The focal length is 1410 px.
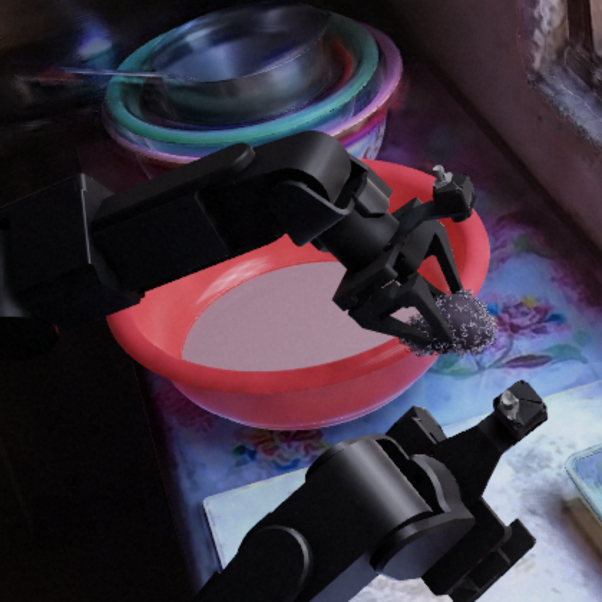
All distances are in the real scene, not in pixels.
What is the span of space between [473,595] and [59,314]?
0.473 metres

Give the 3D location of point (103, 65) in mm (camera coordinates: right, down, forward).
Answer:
(-275, -329, 1969)

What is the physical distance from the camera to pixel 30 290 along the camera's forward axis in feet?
3.904

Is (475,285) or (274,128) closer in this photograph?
(475,285)

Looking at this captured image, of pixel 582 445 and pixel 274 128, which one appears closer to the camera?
pixel 582 445

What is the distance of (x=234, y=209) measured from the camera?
1140 millimetres

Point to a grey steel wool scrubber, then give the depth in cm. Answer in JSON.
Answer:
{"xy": [479, 330], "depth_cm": 114.8}

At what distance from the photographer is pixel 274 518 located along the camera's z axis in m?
0.833

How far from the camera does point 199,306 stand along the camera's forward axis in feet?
4.891

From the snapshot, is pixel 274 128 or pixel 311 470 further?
pixel 274 128

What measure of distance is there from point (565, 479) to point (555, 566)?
0.101 meters

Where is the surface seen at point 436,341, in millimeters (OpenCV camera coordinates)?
(111, 33, 1155)

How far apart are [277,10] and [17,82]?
0.460m

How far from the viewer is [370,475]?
824 millimetres

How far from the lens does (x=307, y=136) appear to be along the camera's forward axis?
1.131 metres

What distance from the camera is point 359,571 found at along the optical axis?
82.8 centimetres

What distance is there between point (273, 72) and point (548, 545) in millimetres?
636

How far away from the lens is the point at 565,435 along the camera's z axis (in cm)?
126.5
